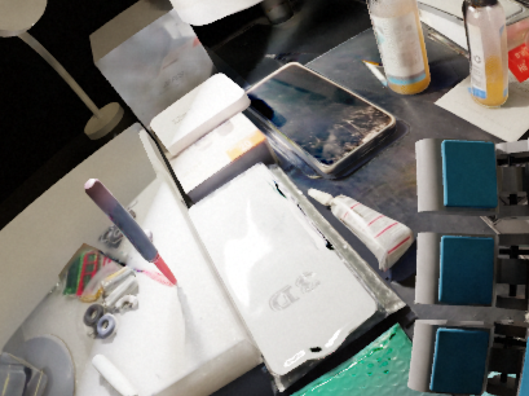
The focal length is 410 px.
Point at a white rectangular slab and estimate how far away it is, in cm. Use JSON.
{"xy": [239, 225], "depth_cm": 30.5}
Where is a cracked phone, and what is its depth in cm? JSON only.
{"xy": [352, 119], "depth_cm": 32.6}
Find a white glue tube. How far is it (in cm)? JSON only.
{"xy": [386, 238], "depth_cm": 24.8}
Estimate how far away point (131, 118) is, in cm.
51.0
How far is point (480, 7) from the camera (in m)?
0.220
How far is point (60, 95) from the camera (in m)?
0.503
